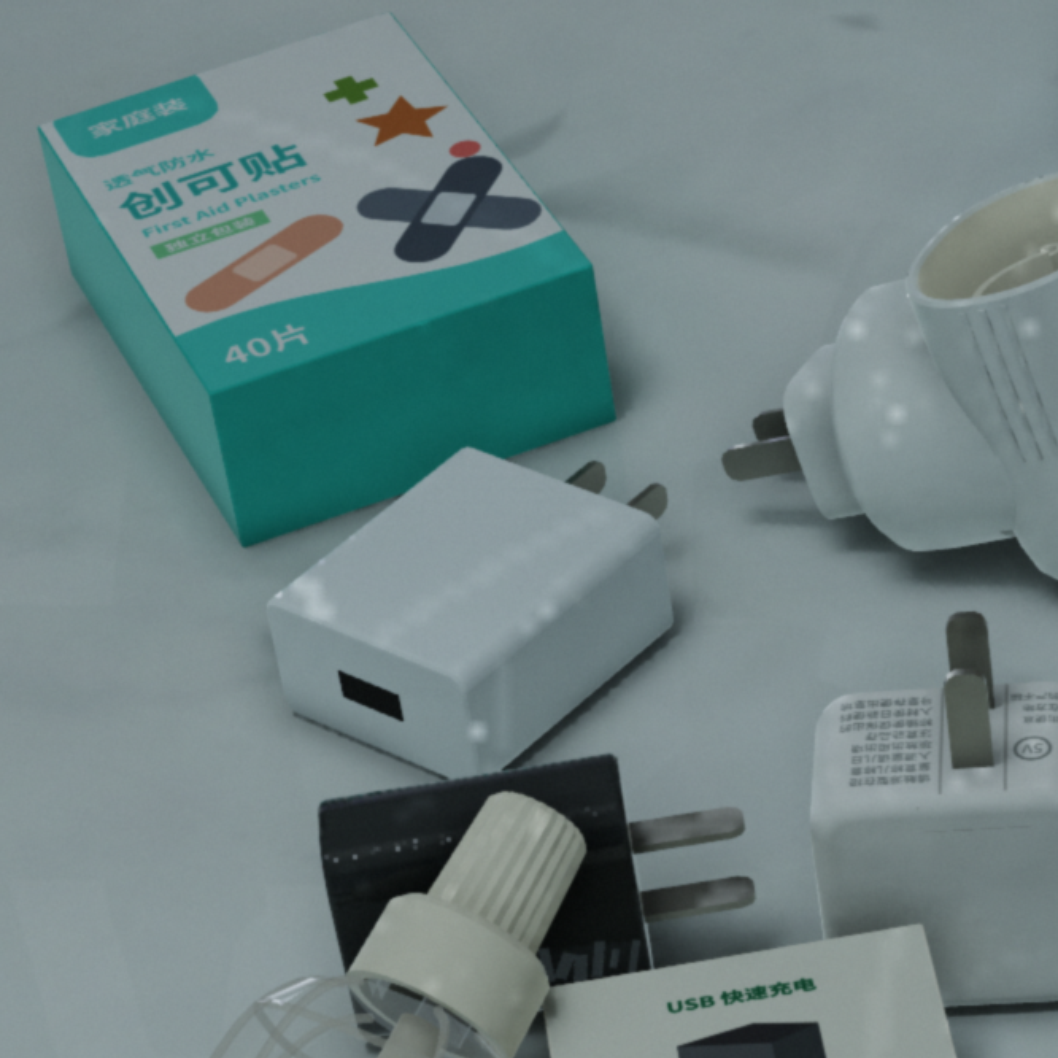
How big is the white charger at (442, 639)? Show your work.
Physical span ≈ 5.6 cm
Opposite edges: (331, 727), (617, 502)
Apparent span = √((617 − 331)² + (727 − 502)²) = 364 px
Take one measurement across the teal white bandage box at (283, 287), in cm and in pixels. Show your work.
Physical span ≈ 8.0 cm
Opposite edges: (116, 345), (541, 200)
Apparent span = √((541 − 116)² + (345 − 200)²) = 449 px
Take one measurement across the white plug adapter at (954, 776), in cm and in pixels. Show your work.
Physical span ≈ 5.5 cm
Opposite edges: (947, 621), (966, 1005)
Apparent span = √((966 − 947)² + (1005 − 621)²) = 384 px
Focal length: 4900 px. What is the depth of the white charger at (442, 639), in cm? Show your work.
Distance from the camera = focal length × physical span ÷ apparent span = 4900 × 5.6 ÷ 364 = 75.4 cm
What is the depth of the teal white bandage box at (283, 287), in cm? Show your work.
Distance from the camera = focal length × physical span ÷ apparent span = 4900 × 8.0 ÷ 449 = 87.3 cm
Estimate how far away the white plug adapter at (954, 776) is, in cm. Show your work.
Distance from the camera = focal length × physical span ÷ apparent span = 4900 × 5.5 ÷ 384 = 70.2 cm
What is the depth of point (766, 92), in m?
0.88
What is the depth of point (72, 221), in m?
0.85
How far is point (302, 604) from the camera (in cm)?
74.7
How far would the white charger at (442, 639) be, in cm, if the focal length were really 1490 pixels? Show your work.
Distance from the camera = focal length × physical span ÷ apparent span = 1490 × 5.6 ÷ 364 = 22.9 cm
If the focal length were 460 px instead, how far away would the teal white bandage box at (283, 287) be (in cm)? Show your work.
Distance from the camera = focal length × physical span ÷ apparent span = 460 × 8.0 ÷ 449 = 8.2 cm
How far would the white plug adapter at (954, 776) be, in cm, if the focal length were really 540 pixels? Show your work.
Distance from the camera = focal length × physical span ÷ apparent span = 540 × 5.5 ÷ 384 = 7.7 cm
